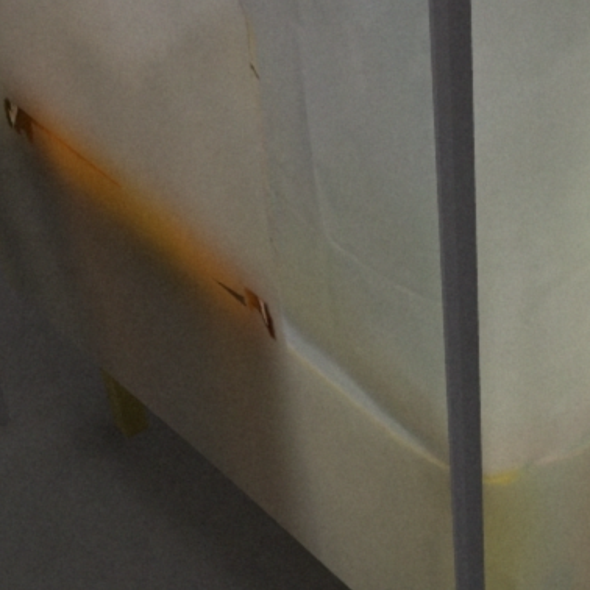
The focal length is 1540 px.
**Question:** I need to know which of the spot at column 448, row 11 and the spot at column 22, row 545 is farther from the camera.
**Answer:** spot at column 22, row 545

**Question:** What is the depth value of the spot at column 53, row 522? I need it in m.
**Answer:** 2.32

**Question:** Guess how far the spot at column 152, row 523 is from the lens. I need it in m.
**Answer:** 2.29

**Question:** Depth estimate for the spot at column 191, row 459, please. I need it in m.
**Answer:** 2.38

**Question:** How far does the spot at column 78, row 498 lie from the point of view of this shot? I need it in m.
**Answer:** 2.34

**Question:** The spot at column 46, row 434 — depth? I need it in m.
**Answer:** 2.45

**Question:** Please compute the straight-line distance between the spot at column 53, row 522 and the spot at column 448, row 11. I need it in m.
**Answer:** 1.60

